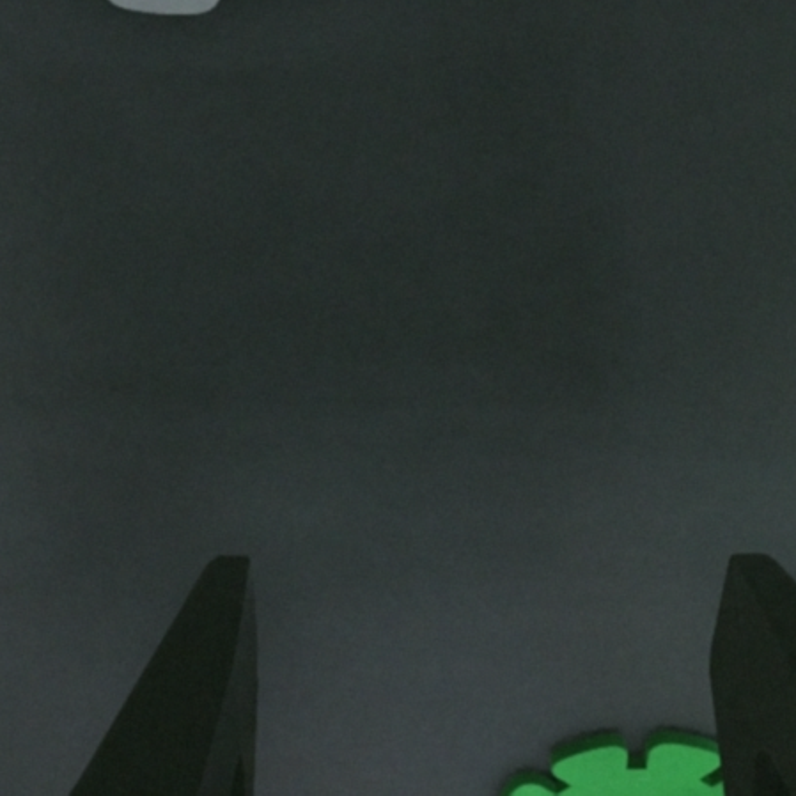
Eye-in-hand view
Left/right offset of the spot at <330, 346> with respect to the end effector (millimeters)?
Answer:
Left: 13 millimeters
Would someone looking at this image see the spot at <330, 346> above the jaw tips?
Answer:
Yes
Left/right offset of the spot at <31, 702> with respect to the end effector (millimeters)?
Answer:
Left: 46 millimeters
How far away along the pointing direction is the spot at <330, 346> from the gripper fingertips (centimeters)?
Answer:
2.2 centimeters
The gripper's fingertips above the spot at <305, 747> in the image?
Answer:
Yes
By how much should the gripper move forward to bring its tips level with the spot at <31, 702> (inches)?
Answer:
0.8 inches
